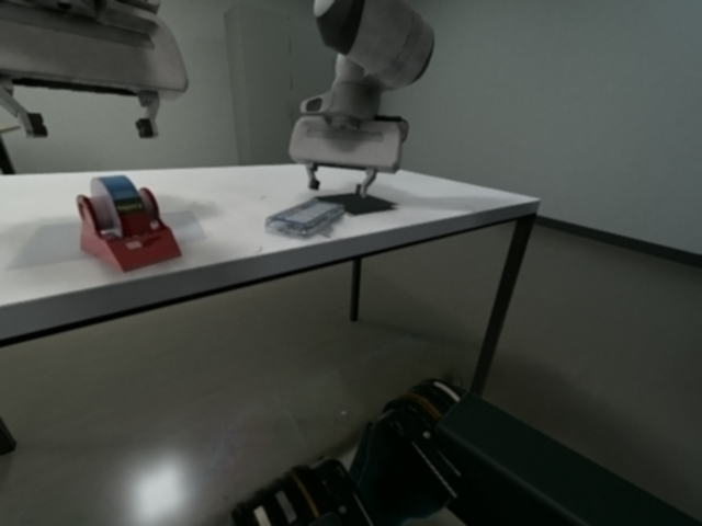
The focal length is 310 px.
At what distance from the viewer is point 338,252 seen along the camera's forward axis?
429mm

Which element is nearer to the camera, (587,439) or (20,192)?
(20,192)

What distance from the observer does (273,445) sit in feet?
3.009

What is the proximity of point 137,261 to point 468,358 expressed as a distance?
1.277 m

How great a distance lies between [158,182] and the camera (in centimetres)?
70.4

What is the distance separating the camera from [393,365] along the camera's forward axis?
1242 millimetres

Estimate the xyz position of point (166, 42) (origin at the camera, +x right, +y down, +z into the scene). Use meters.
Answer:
(-0.202, -0.242, 0.340)

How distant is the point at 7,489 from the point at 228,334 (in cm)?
71.9

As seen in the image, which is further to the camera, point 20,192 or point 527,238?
point 527,238

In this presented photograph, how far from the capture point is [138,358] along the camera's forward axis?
3.978 feet

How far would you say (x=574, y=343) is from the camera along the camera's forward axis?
142.4cm

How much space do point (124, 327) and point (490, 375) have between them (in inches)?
62.02

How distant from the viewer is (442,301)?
170.8 cm

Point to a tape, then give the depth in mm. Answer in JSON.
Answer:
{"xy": [131, 209], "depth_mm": 317}

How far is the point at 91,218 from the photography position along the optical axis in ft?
1.004

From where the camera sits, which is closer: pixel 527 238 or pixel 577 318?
pixel 527 238

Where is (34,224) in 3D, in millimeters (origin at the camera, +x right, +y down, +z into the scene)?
(-428, -53, 421)

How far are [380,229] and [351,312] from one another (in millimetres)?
1065
